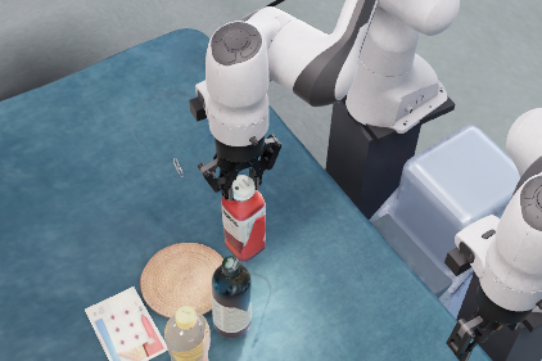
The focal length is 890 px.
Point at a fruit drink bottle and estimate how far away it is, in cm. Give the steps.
Pixel: (189, 348)
Opposite edges: (169, 355), (207, 351)
Size in pixels = sqrt((207 - 169)^2 + (355 - 351)^2) = 38 px
Actual size ≈ 5.8 cm
Depth = focal length * actual size / size in pixels = 890 * 5.8 / 38 = 135.8 cm
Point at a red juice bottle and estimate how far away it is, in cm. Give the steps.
Pixel: (242, 238)
Opposite edges: (223, 229), (265, 224)
Size in pixels = sqrt((265 - 223)^2 + (229 - 224)^2) = 42 px
Actual size ≈ 7.6 cm
Depth = focal length * actual size / size in pixels = 890 * 7.6 / 42 = 161.0 cm
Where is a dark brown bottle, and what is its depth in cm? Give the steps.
Pixel: (231, 306)
Opposite edges: (211, 300), (251, 300)
Size in pixels = 251 - 211 = 40 px
Actual size ≈ 6.5 cm
Depth = focal length * actual size / size in pixels = 890 * 6.5 / 40 = 144.6 cm
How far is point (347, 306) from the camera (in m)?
1.61
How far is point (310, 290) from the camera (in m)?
1.62
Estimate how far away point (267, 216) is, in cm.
171.3
